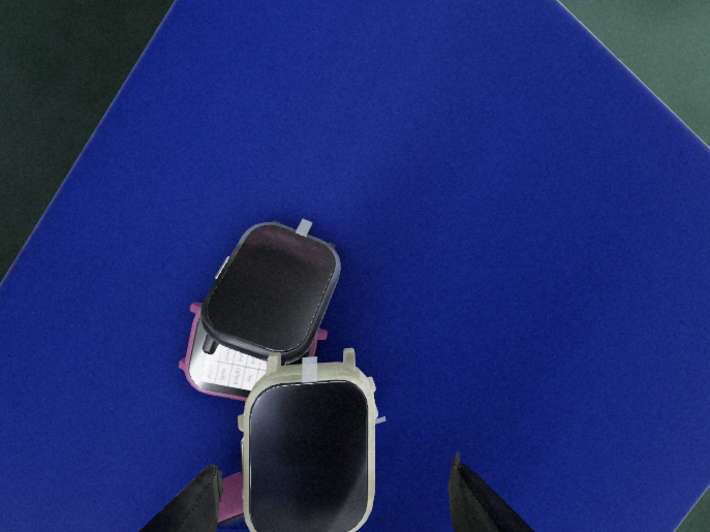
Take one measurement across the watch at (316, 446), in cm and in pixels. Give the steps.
Actual span ≈ 4.0 cm
Opposite edges: (241, 446), (375, 446)
Span in pixels = 375 − 241 = 134 px
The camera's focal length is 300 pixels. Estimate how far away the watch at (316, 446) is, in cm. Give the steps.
Distance from the camera = focal length × actual span ÷ span in pixels = 300 × 4.0 ÷ 134 = 9.0 cm
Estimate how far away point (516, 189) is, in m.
0.14
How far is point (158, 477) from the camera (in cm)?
13.8
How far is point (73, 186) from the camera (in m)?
0.12
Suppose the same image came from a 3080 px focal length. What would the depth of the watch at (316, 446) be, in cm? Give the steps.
Distance from the camera = focal length × actual span ÷ span in pixels = 3080 × 4.0 ÷ 134 = 91.9 cm
